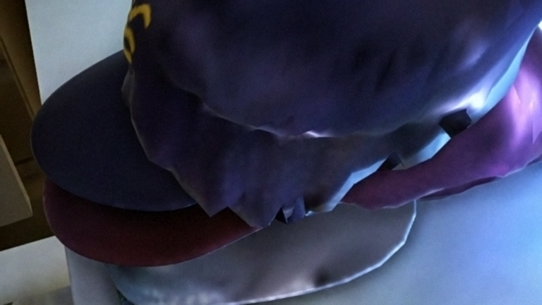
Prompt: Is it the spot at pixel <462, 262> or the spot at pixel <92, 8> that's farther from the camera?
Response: The spot at pixel <92, 8>.

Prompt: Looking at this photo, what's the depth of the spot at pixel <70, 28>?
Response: 45.9 inches.

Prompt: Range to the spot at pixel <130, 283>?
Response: 39.3 inches.

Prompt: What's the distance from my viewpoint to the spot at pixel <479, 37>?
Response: 35.2 inches.

